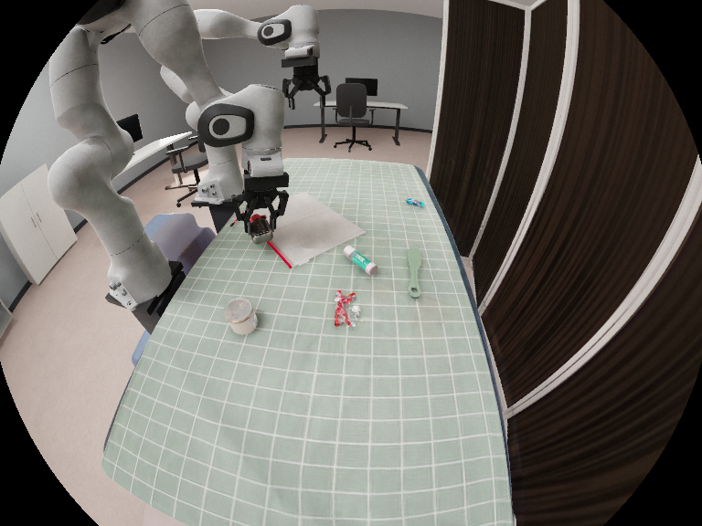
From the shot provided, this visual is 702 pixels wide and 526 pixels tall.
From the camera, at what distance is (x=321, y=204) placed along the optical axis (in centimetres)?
80.8

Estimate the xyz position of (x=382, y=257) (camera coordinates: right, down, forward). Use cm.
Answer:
(7.7, -1.2, 60.7)

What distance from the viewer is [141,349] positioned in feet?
2.61

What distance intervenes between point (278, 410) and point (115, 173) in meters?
0.55

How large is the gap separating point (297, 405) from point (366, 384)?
0.376 ft

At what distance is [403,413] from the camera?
33.0cm

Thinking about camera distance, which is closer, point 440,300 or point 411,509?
point 411,509

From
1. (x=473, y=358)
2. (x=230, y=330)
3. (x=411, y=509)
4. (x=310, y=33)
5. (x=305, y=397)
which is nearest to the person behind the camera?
(x=411, y=509)

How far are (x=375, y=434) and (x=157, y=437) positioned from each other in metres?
0.36

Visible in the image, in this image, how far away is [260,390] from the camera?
1.154 ft

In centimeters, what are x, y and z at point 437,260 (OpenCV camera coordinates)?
(21.6, -0.6, 60.3)

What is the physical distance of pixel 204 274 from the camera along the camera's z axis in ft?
1.80

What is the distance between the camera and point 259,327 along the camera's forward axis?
1.464ft

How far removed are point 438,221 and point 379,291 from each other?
1.187ft

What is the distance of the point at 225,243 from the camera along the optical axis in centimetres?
64.6

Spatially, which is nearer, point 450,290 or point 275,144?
point 275,144

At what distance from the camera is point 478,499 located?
0.21 meters
